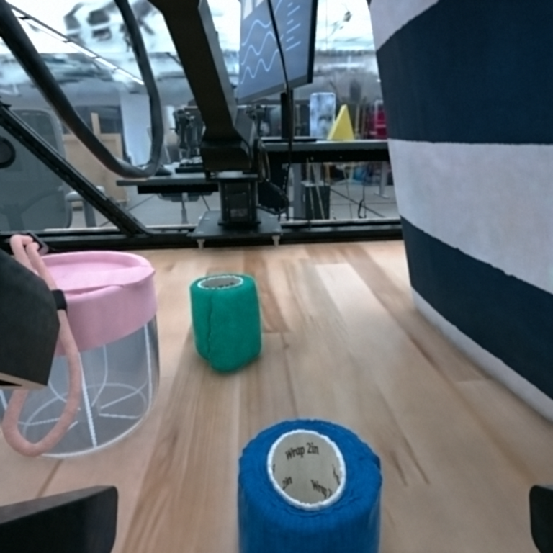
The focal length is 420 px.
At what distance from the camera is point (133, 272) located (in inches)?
8.26

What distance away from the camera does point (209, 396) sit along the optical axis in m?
0.26

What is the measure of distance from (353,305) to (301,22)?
31.27 inches

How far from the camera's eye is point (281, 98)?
1172mm

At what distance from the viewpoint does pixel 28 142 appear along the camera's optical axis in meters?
0.55

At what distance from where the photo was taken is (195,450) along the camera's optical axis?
213mm

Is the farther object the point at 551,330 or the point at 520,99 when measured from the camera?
the point at 551,330

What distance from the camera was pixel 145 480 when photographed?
195mm

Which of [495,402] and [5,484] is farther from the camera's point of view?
[495,402]

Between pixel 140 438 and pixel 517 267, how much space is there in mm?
211

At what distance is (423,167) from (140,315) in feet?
0.64

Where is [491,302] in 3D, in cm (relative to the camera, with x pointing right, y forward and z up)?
(12.0, 23.2, -1.5)

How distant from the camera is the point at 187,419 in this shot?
237 millimetres

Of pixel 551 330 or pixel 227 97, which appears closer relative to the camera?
pixel 551 330

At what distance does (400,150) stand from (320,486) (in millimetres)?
241

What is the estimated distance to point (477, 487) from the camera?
0.613 ft

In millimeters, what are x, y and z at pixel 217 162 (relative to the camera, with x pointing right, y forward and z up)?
(-80, 562, 155)

